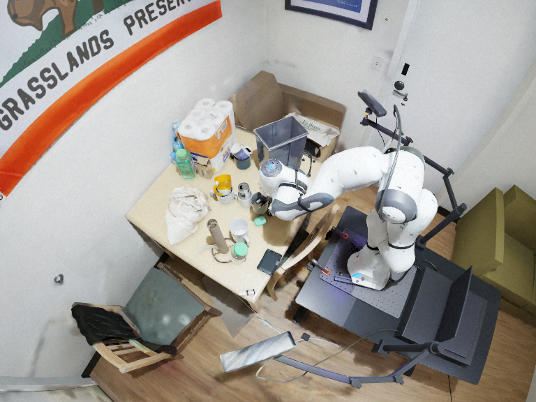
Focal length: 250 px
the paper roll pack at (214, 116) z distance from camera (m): 1.30
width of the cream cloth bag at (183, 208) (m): 0.19
